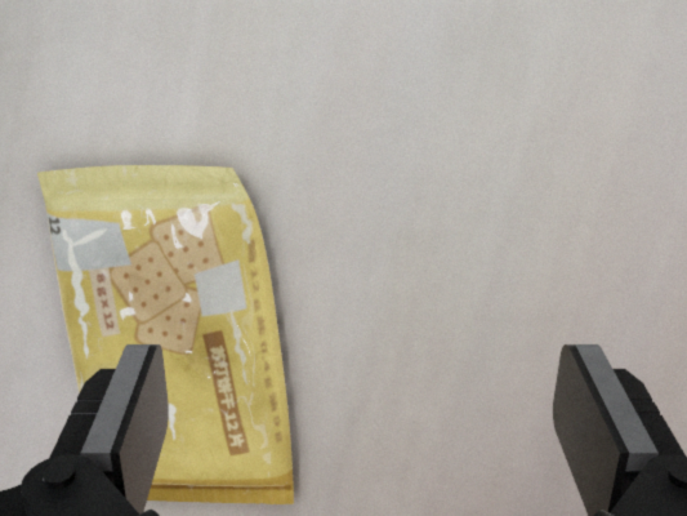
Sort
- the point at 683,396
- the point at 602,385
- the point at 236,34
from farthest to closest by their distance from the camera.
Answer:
1. the point at 683,396
2. the point at 236,34
3. the point at 602,385

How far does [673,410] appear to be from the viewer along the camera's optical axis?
1.170 ft

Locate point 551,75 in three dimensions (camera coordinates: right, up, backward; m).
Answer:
(0.084, 0.074, -0.327)

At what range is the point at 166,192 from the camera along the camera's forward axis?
332mm

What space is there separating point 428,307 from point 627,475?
21.5cm

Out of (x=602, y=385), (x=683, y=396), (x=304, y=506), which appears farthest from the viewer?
(x=304, y=506)

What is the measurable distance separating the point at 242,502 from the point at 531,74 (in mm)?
227

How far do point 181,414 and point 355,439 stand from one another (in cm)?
8.0

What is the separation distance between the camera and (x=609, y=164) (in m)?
0.33

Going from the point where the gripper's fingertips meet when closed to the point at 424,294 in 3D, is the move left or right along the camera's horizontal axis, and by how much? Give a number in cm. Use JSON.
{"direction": "right", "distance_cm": 3.2}

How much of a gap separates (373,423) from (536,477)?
0.258ft

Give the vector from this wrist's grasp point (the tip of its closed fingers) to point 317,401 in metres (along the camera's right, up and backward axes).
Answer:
(-0.016, -0.042, -0.186)

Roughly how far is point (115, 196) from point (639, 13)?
0.733ft

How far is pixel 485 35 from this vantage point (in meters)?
0.33

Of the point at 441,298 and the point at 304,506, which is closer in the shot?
the point at 441,298

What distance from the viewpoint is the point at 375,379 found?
1.189ft

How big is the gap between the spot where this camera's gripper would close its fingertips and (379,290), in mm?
173

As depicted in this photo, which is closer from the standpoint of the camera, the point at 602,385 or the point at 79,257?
the point at 602,385

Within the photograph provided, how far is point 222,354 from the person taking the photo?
340mm

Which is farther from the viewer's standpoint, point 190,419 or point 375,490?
point 375,490

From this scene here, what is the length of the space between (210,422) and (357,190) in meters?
0.12

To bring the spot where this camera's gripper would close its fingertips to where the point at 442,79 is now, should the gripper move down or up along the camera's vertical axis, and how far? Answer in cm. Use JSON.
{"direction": "up", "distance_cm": 9.7}

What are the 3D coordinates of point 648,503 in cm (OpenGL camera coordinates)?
(4.7, -3.8, -12.6)

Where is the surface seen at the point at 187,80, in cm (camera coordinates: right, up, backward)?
(-6.5, 7.4, -33.7)

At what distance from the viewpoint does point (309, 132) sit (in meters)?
0.34

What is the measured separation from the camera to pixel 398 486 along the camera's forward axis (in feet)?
1.23

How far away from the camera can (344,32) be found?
328 millimetres
